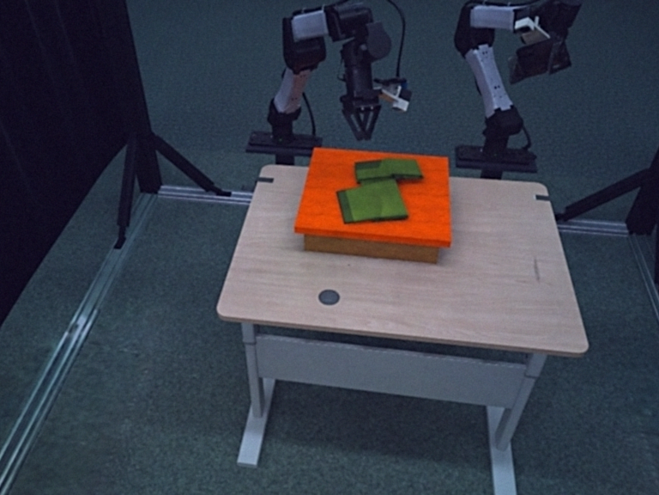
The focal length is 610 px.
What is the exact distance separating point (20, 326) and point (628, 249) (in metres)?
2.354

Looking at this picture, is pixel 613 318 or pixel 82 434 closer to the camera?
pixel 82 434

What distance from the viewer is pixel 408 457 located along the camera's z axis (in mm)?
1799

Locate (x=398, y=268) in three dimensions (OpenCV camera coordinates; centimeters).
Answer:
(16.3, 5.0, 145.6)

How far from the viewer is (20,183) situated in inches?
86.54

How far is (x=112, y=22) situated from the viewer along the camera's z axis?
216.1 cm

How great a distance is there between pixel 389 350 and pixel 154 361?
87.9cm

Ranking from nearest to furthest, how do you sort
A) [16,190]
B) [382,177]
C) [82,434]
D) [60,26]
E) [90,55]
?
[382,177], [82,434], [16,190], [60,26], [90,55]

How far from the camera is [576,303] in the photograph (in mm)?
1386

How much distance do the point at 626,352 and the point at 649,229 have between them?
2.122 ft

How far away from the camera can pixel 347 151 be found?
5.434 ft

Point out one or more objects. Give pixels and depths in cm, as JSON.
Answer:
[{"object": "wooden platform", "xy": [312, 212], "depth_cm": 145.8}, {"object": "green cloth", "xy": [371, 201], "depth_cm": 147.3}]

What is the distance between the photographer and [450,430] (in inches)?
73.60

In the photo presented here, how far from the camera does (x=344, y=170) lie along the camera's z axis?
5.216 feet

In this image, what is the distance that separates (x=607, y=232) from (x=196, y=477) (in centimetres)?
186.9

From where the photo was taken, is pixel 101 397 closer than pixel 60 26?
Yes

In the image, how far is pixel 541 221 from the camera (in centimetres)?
159.9

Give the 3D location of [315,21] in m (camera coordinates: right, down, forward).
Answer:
(-0.033, -0.506, 1.361)
